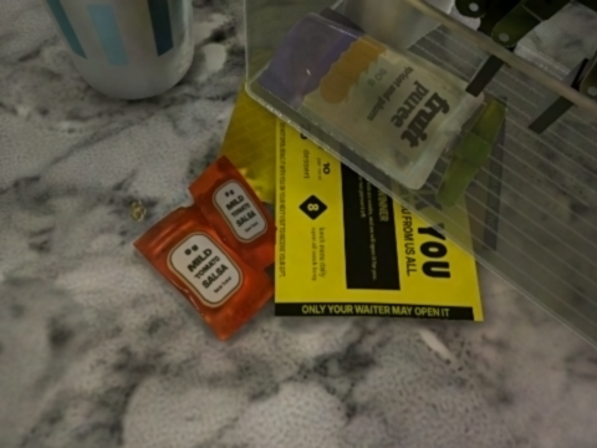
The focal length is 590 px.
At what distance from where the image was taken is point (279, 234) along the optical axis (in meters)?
0.306

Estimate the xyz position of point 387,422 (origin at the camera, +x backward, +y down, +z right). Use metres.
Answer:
(-0.273, 0.091, 0.041)

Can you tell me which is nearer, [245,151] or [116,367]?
[116,367]

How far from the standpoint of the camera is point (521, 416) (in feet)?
0.912

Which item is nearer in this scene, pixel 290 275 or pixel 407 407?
pixel 407 407

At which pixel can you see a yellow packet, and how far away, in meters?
(358, 245), 0.306 meters

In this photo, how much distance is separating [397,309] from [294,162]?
97 mm

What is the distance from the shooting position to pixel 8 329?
279 mm

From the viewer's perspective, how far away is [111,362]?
0.275 meters

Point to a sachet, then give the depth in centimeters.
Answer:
(244, 234), 30.1 centimeters

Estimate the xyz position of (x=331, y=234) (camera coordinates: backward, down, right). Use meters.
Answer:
(-0.308, 0.005, 0.017)

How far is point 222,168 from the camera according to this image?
0.320m

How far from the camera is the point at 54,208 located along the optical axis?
0.307m

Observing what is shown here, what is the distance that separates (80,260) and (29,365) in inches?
2.16

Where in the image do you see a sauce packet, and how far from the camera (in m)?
(231, 298), 0.287 m

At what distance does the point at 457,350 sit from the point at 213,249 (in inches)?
5.08

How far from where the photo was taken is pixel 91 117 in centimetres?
33.2

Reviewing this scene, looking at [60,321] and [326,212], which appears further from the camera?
[326,212]

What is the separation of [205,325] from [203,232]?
48 mm

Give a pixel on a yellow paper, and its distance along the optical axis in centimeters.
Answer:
(254,137), 33.1 centimeters

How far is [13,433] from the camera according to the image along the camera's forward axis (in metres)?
0.259
